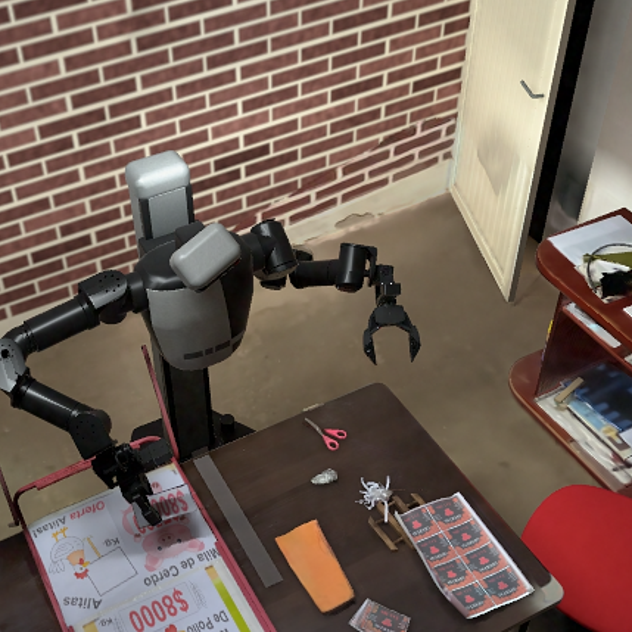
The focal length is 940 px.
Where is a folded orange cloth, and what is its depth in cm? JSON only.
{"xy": [323, 563], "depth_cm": 232.2}
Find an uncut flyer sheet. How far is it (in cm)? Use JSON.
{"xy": [491, 578], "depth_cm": 227.0}
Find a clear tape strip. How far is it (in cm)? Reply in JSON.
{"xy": [260, 560], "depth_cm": 235.6}
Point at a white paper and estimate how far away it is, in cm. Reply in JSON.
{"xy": [595, 233], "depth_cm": 326.2}
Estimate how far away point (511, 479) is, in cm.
339.3
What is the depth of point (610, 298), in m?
3.018
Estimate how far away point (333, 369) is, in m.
3.860
